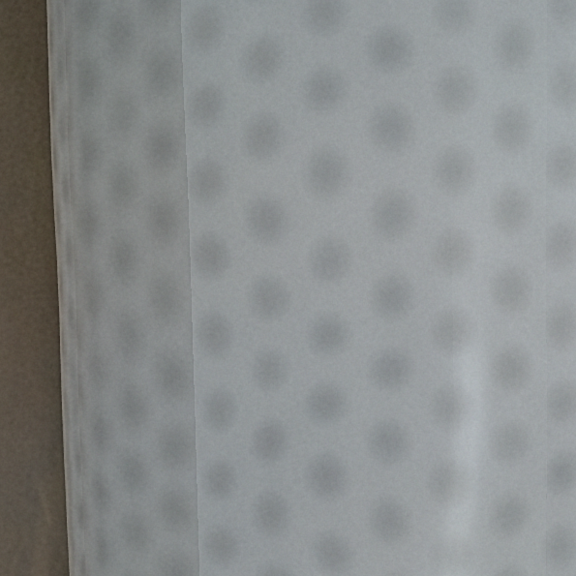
pixel x=12, y=446 observed depth = 273 mm.
pixel x=25, y=280 camera range = 270 mm.
distance from camera to pixel x=61, y=483 = 274 mm.
pixel x=61, y=483 distance from pixel x=24, y=388 = 25 mm.
pixel x=54, y=426 z-depth = 273 mm.
pixel x=51, y=206 z-depth = 270 mm.
pixel x=29, y=227 z-depth = 270 mm.
pixel x=12, y=446 / pixel x=29, y=227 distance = 54 mm.
